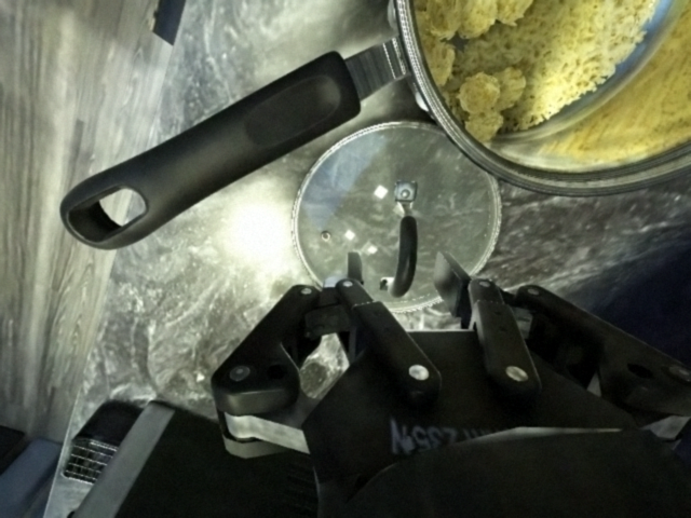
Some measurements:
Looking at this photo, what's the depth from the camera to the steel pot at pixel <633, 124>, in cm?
14.7 centimeters
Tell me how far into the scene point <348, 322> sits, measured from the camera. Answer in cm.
12.7 centimeters
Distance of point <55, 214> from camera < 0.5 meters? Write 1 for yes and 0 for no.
0
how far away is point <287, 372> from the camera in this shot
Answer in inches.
3.2 inches
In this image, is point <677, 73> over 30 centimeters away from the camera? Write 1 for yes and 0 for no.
0
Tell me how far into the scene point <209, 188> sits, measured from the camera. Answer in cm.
10.5 centimeters
